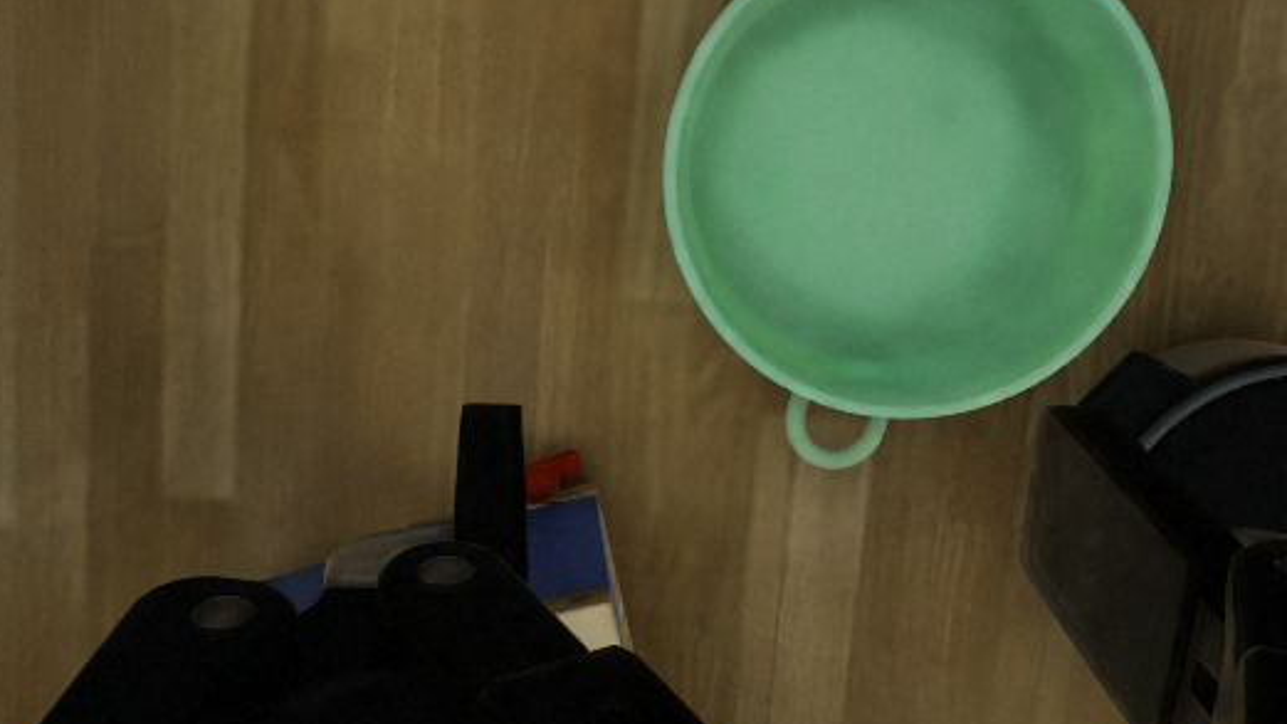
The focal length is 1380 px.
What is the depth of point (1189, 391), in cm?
43.2
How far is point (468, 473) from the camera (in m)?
0.143
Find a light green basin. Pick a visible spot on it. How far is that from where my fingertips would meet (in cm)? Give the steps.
Where the fingertips would meet: pixel (765, 466), depth ~ 17.0 cm
Light green basin: pixel (910, 221), depth ~ 47.8 cm
Ahead = object depth - fingertip depth = 47.8 - 17.0 = 30.8 cm
Right of the fingertips ~ 11.0 cm
Down from the fingertips ~ -5.6 cm
Total distance = sqrt(ahead**2 + right**2 + down**2) = sqrt(30.8**2 + 11.0**2 + (-5.6)**2) = 33.2 cm
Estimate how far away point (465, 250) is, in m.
0.487
